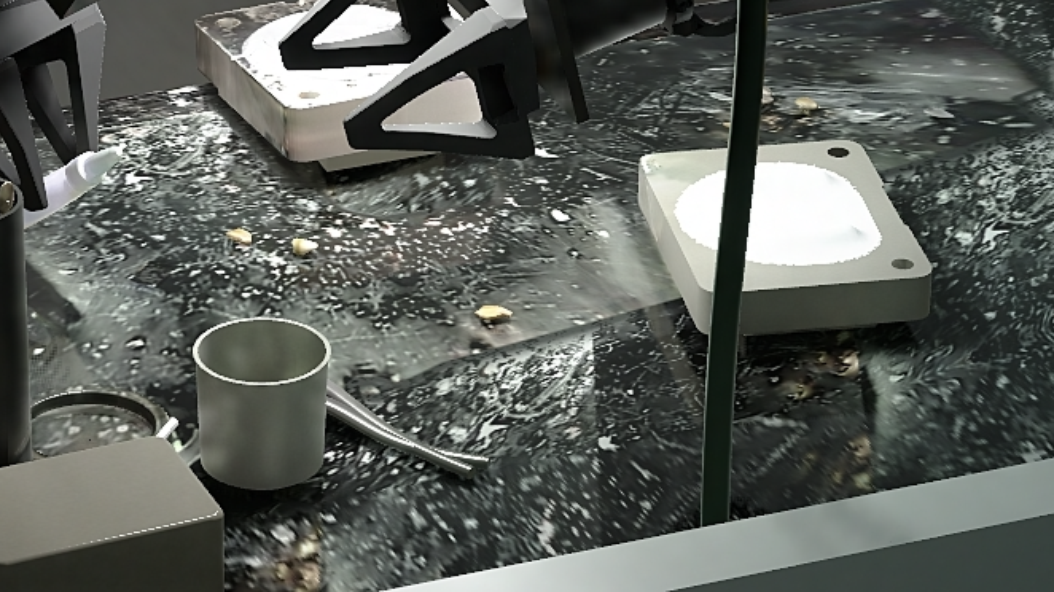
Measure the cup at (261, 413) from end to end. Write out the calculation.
Physical size ≈ 7.8 cm
Endpoints: (261, 318), (261, 489)
Apparent size = 489 - 318 = 171 px
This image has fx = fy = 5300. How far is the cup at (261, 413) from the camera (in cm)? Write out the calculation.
Distance = focal length * physical size / apparent size = 5300 * 7.8 / 171 = 241.8 cm
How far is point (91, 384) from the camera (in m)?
2.39
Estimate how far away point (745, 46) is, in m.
2.08
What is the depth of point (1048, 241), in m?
2.52
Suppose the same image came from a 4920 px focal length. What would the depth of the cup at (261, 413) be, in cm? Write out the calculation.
Distance = focal length * physical size / apparent size = 4920 * 7.8 / 171 = 224.4 cm
